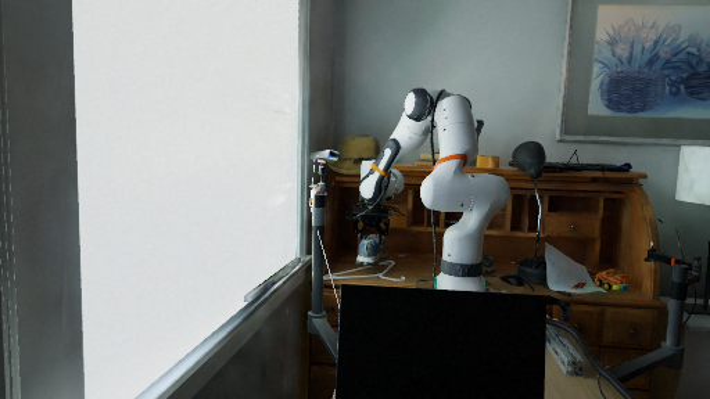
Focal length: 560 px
(1) Check whether the distance from the camera to the black keyboard @ (x=615, y=169) is below 3 ft. (Y/N)
Solution: N
(2) What distance is pixel (x=702, y=380) from the camera at?
Solution: 7.0 ft
(3) Is the distance from the camera to the white paper @ (x=558, y=279) smaller than the distance from the camera to pixel (x=412, y=352)? (Y/N)
Solution: N
(4) Say the depth of the dark grey desk lamp @ (x=531, y=162).
Solution: 6.9 ft
(5) the camera and the wooden furniture @ (x=565, y=227) less than 3 ft apart? (Y/N)
Solution: N
(6) From the camera's point of view, is the grey blue shoe @ (x=365, y=255) more than 5 ft away? (Y/N)
Solution: Y
(7) Using depth, how far is the grey blue shoe @ (x=365, y=255) from the black keyboard @ (x=615, y=169)?
Solution: 3.5 ft
